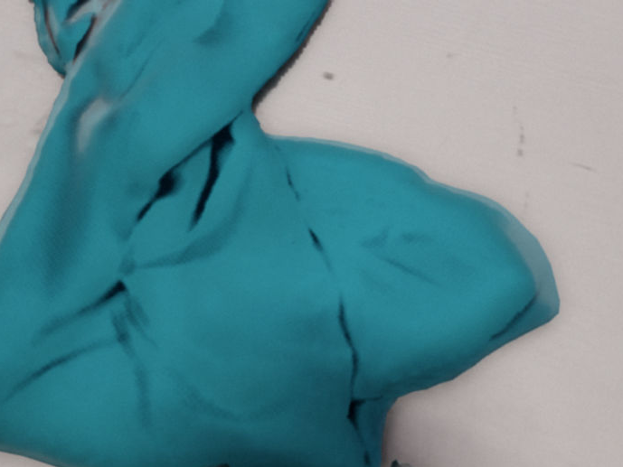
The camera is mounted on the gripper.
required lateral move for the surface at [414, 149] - right
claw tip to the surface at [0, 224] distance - 0.18 meters
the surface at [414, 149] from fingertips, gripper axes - 0.05 meters right, 0.09 meters up, 0.11 meters forward
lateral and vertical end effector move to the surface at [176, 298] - 0.06 meters left, 0.03 meters up
